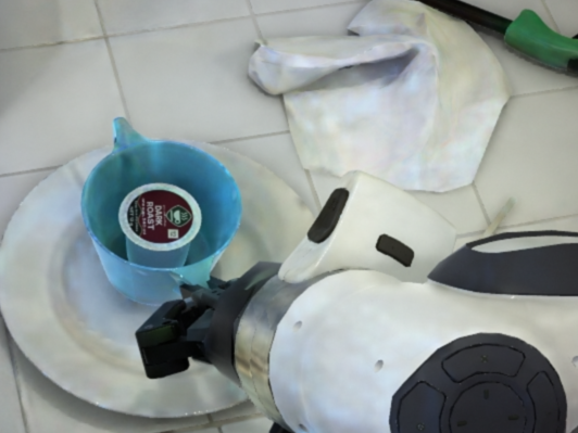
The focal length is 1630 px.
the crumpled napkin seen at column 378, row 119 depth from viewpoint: 115.1 cm
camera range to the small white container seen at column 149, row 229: 99.4 cm
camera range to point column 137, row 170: 102.8 cm
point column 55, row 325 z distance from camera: 101.9 cm
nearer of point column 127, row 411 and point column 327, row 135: point column 127, row 411
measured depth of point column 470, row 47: 120.4 cm
